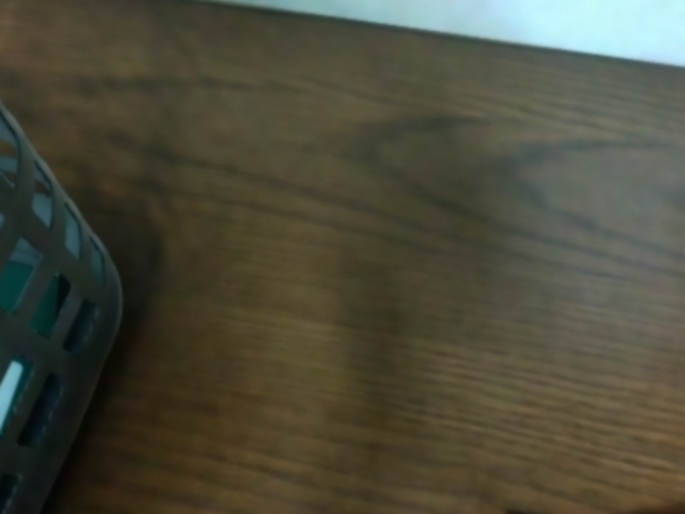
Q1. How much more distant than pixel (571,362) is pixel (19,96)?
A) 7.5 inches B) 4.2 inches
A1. B) 4.2 inches

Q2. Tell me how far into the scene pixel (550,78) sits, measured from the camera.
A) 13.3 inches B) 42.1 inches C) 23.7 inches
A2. A) 13.3 inches

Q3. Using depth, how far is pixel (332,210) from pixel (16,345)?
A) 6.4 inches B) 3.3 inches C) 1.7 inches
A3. A) 6.4 inches

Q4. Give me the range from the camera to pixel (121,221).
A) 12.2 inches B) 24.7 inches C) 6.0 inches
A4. A) 12.2 inches

